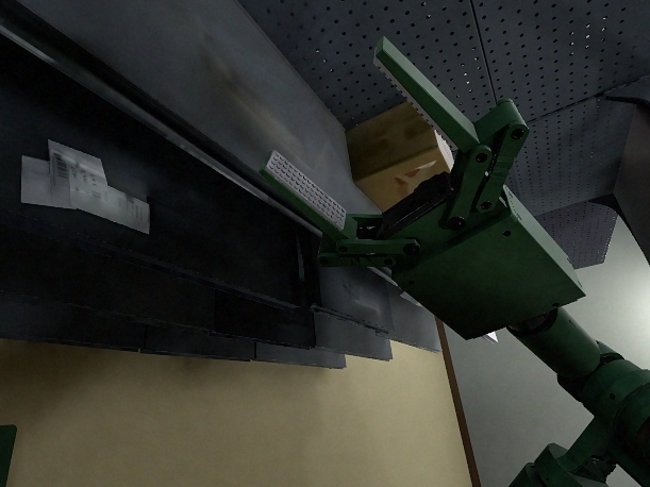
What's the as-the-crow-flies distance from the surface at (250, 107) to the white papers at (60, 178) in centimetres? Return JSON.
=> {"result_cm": 29.6}
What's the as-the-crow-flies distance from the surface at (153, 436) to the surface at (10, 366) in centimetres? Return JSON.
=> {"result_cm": 52.5}
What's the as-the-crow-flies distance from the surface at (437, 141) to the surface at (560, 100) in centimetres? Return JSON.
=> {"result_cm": 33.8}
